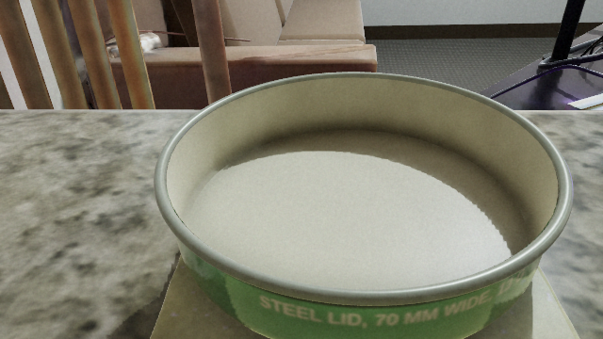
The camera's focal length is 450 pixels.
Distance of the surface at (x=54, y=115) from the lens (inches)?
7.4 inches
Assess if the surface at (x=565, y=97) is at a larger distance from the camera than the green metal jar lid at (x=302, y=175). Yes or no?
yes
Q: distance between the surface at (x=407, y=80) and the green metal jar lid at (x=302, y=175) (inches)?
1.4 inches
